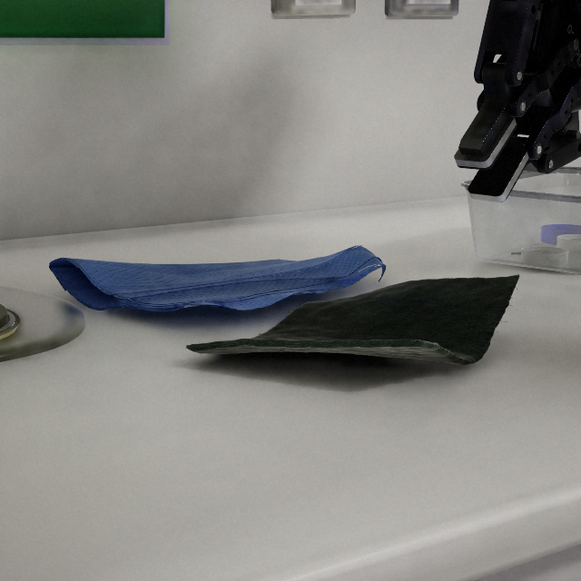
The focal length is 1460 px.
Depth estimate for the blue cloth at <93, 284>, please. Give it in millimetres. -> 848
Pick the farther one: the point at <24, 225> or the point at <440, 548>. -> point at <24, 225>
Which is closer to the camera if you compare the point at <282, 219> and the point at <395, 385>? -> point at <395, 385>
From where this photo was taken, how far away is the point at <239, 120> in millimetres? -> 1131
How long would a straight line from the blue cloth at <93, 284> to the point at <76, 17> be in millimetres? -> 259
